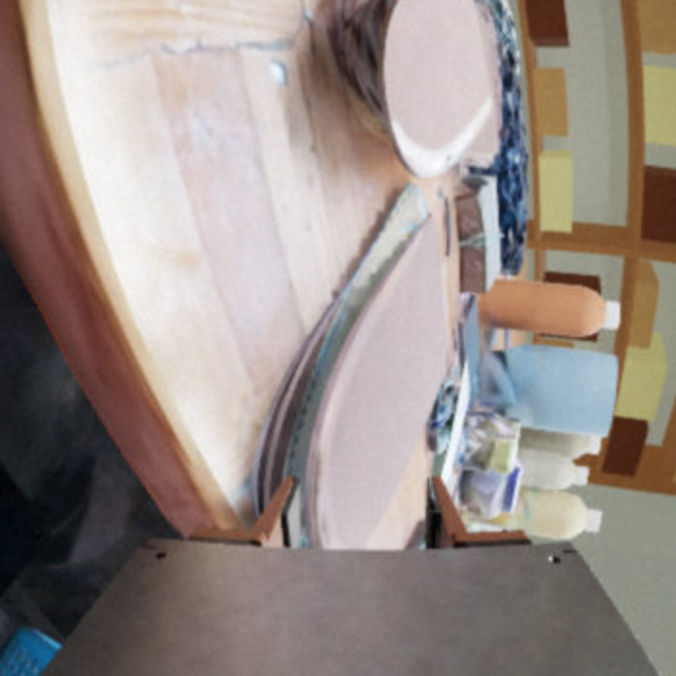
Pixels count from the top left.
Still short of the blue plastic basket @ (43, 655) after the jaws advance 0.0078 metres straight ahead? Yes.
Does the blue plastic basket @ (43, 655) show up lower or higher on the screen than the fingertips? Lower.
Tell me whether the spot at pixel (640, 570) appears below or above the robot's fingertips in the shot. Below.
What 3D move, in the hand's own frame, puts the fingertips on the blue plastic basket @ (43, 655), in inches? left by 11; down by 7; forward by 1
